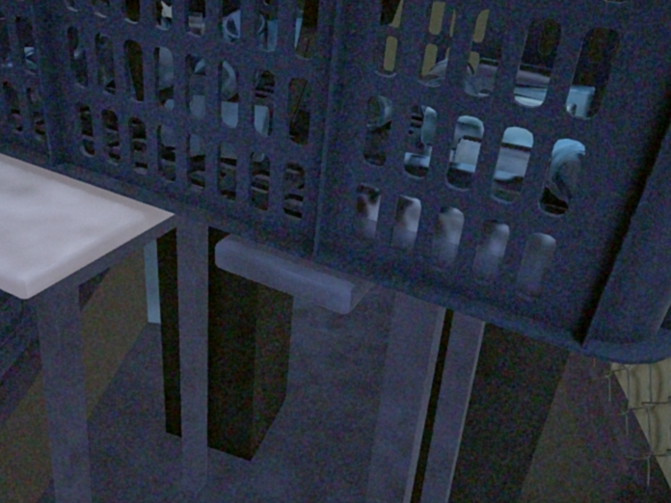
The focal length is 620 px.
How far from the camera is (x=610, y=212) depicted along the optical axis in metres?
0.211

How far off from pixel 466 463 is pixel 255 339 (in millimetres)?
305

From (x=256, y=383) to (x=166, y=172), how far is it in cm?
57.4

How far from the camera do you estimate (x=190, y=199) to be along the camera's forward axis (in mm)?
296

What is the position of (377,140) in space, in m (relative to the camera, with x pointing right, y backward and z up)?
(0.027, -0.397, 0.071)

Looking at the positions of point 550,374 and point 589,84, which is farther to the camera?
point 550,374

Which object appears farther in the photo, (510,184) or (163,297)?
(163,297)

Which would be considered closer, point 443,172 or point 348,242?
point 443,172

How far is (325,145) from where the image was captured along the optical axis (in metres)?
0.241

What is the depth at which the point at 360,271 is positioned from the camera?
0.260 m

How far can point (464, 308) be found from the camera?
0.799 feet

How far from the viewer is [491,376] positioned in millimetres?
719

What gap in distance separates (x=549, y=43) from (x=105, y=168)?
1.317 ft

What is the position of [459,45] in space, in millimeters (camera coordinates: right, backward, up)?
(42, -210, 70)

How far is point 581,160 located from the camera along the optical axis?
0.314m

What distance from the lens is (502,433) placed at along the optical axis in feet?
2.467

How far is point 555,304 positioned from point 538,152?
5.9cm
